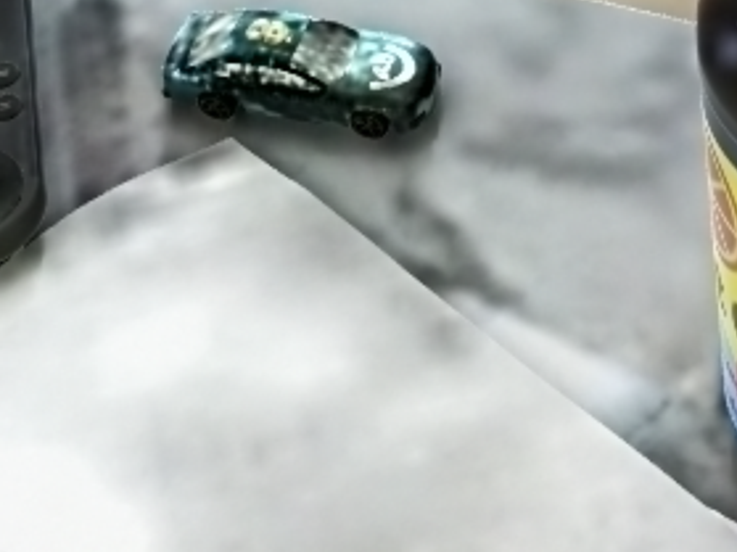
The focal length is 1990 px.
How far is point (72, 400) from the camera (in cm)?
46.4
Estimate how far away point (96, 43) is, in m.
0.53
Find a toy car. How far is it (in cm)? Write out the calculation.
Location: (239, 64)
Opposite edges: (166, 55), (440, 89)
Span in pixels = √((440 - 166)² + (89 - 55)²) = 276 px
True span ≈ 7.2 cm
Distance = focal length · true span / span in pixels = 1990 · 7.2 / 276 = 51.9 cm
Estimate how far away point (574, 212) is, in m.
0.49
